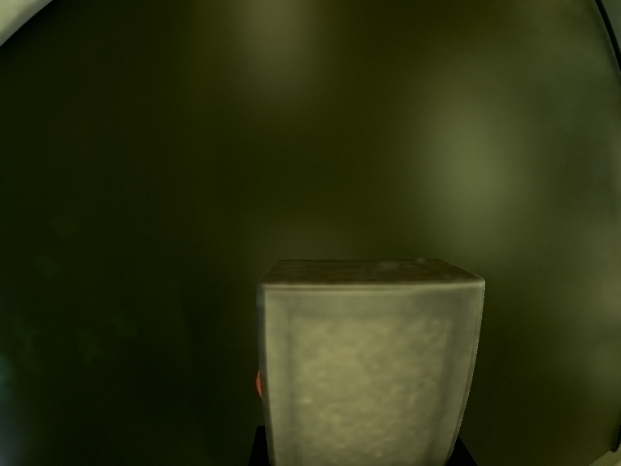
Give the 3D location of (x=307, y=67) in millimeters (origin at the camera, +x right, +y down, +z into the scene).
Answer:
(-1, -74, 123)

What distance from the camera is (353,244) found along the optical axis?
0.129 meters

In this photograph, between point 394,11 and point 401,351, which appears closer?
point 401,351

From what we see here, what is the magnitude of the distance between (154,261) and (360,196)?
97mm

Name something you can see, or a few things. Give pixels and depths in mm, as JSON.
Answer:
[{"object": "grey block", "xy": [364, 345], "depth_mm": 60}]

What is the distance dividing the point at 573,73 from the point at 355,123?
0.160 m

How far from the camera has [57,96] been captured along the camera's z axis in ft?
0.392

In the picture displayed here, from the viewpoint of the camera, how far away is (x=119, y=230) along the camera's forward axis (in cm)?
12.6

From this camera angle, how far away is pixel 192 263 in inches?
5.04

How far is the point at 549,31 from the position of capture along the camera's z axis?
12.3cm

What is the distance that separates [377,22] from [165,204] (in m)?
0.132

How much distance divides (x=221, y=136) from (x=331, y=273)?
0.291 ft

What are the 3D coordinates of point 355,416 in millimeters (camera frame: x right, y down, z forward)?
(10, 42, 62)

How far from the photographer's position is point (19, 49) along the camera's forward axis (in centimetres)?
11.4

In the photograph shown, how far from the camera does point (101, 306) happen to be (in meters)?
0.128

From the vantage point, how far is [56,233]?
0.125m

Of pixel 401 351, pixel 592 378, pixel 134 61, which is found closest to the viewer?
pixel 401 351

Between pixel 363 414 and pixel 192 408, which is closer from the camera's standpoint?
pixel 363 414
